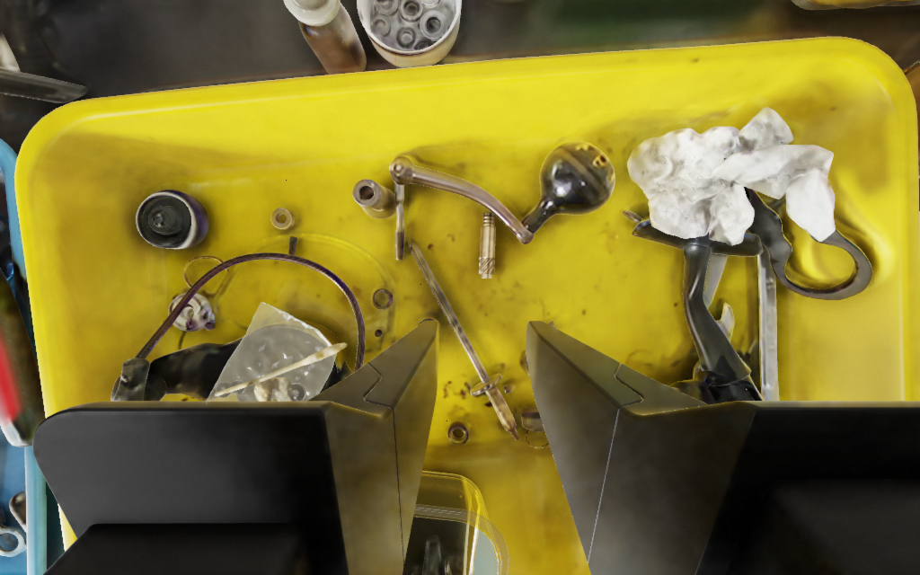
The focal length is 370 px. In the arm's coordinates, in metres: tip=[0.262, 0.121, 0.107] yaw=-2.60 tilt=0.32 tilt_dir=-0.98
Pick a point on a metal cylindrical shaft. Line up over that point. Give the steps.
Metal cylindrical shaft: at (488, 262)
Going straight down, the gripper lands at: (473, 308)
Gap right in the picture ≈ 0.007 m
Gap up in the picture ≈ 0.024 m
Picture right, in the arm's axes = (cos(yaw), sin(yaw)) = (cos(-2.60), sin(-2.60)) = (-0.857, -0.516)
Picture up, in the arm's axes = (-sin(yaw), cos(yaw)) = (0.516, -0.857)
Move = gap right × picture right + gap up × picture up = 0.007 × (-0.857, -0.516) + 0.024 × (0.516, -0.857) = (0.006, -0.024) m
Target = tip + move = (0.262, 0.121) + (0.006, -0.024) = (0.268, 0.097) m
Distance to move = √(0.006² + (-0.024)²) = 0.025 m
Lined up before moving (within 0.02 m)? 0.025 ≥ 0.02, so no
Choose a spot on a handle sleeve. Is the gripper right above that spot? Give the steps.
Handle sleeve: at (369, 191)
Going straight down, the gripper lands at: (473, 308)
Gap right in the picture ≈ -0.050 m
Gap up in the picture ≈ 0.057 m
Picture right, in the arm's axes = (cos(yaw), sin(yaw)) = (cos(-2.60), sin(-2.60)) = (-0.857, -0.516)
Picture up, in the arm's axes = (-sin(yaw), cos(yaw)) = (0.516, -0.857)
Move = gap right × picture right + gap up × picture up = -0.050 × (-0.857, -0.516) + 0.057 × (0.516, -0.857) = (0.072, -0.023) m
Target = tip + move = (0.262, 0.121) + (0.072, -0.023) = (0.334, 0.098) m
Distance to move = √(0.072² + (-0.023)²) = 0.076 m
Lined up (within 0.02 m)? 0.076 ≥ 0.02, so no
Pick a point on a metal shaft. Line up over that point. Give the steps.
Metal shaft: at (432, 283)
Going straight down, the gripper lands at: (473, 308)
Gap right in the picture ≈ -0.021 m
Gap up in the picture ≈ 0.014 m
Picture right, in the arm's axes = (cos(yaw), sin(yaw)) = (cos(-2.60), sin(-2.60)) = (-0.857, -0.516)
Picture up, in the arm's axes = (-sin(yaw), cos(yaw)) = (0.516, -0.857)
Move = gap right × picture right + gap up × picture up = -0.021 × (-0.857, -0.516) + 0.014 × (0.516, -0.857) = (0.025, -0.001) m
Target = tip + move = (0.262, 0.121) + (0.025, -0.001) = (0.287, 0.120) m
Distance to move = √(0.025² + (-0.001)²) = 0.025 m
Lined up before moving (within 0.02 m)? 0.025 ≥ 0.02, so no
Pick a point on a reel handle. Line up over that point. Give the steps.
Reel handle: at (579, 190)
Going straight down, the gripper lands at: (473, 308)
Gap right in the picture ≈ 0.045 m
Gap up in the picture ≈ 0.055 m
Picture right, in the arm's axes = (cos(yaw), sin(yaw)) = (cos(-2.60), sin(-2.60)) = (-0.857, -0.516)
Picture up, in the arm's axes = (-sin(yaw), cos(yaw)) = (0.516, -0.857)
Move = gap right × picture right + gap up × picture up = 0.045 × (-0.857, -0.516) + 0.055 × (0.516, -0.857) = (-0.010, -0.070) m
Target = tip + move = (0.262, 0.121) + (-0.010, -0.070) = (0.252, 0.051) m
Distance to move = √((-0.010)² + (-0.070)²) = 0.071 m
Lined up before moving (within 0.02 m)? 0.071 ≥ 0.02, so no
